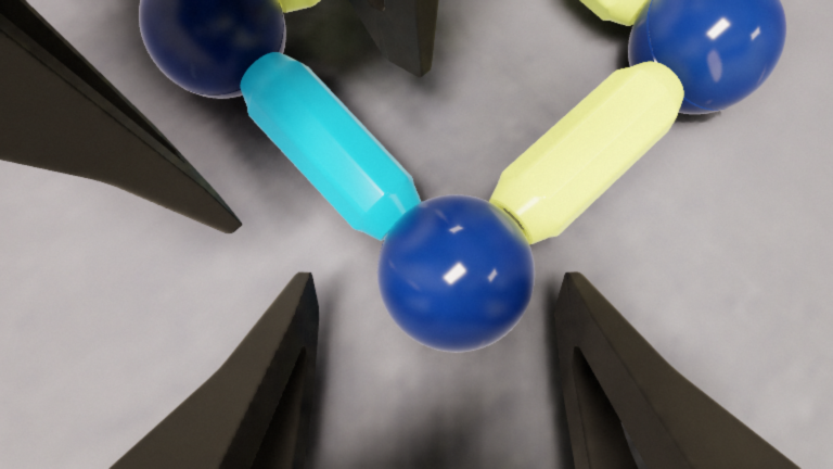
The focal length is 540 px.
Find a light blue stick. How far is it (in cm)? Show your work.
Position in the image: (376, 200)
Edges: (299, 169), (355, 116)
Span in pixels = √((355 − 299)² + (169 − 116)²) = 77 px
True span ≈ 1.9 cm
Depth = focal length × true span / span in pixels = 540 × 1.9 / 77 = 13.3 cm
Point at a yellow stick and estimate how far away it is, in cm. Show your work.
Position in the image: (541, 203)
Edges: (562, 117), (619, 176)
Span in pixels = √((619 − 562)² + (176 − 117)²) = 82 px
True span ≈ 1.9 cm
Depth = focal length × true span / span in pixels = 540 × 1.9 / 82 = 12.5 cm
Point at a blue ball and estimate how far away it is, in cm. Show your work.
Position in the image: (473, 275)
Edges: (456, 194), (456, 352)
Span in pixels = 352 − 194 = 158 px
True span ≈ 3.3 cm
Depth = focal length × true span / span in pixels = 540 × 3.3 / 158 = 11.3 cm
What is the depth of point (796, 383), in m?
0.130
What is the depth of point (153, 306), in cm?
13.6
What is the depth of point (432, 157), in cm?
14.6
